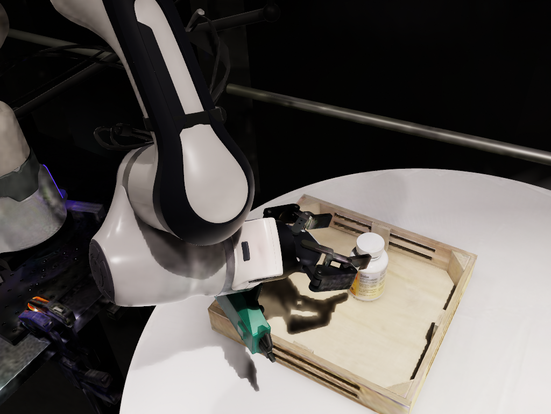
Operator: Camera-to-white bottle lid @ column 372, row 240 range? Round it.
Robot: 79 centimeters.
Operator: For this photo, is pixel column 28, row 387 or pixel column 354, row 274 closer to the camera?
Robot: Pixel column 354, row 274.
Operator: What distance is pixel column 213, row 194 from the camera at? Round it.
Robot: 49 centimeters.
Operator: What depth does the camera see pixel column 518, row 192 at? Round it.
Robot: 101 centimeters.
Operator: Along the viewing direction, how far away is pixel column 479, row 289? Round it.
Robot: 85 centimeters.
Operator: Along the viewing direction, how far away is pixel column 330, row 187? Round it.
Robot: 104 centimeters.
